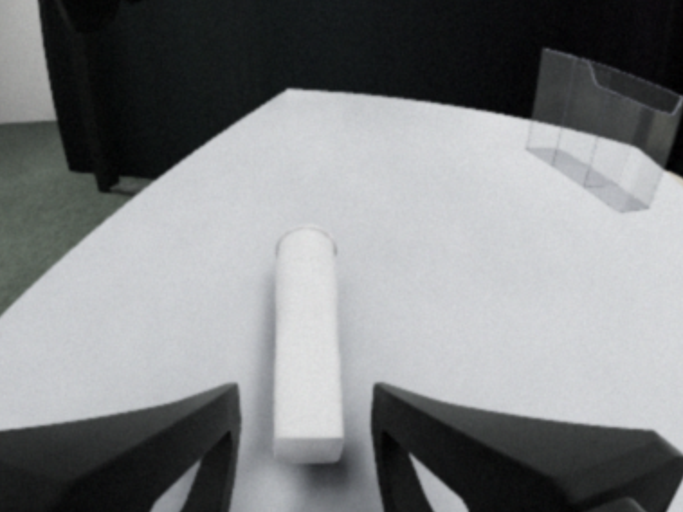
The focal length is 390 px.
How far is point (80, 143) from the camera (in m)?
1.633
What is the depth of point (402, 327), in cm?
14.2
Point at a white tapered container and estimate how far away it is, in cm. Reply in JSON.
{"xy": [310, 274], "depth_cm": 13.3}
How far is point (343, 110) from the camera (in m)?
0.399
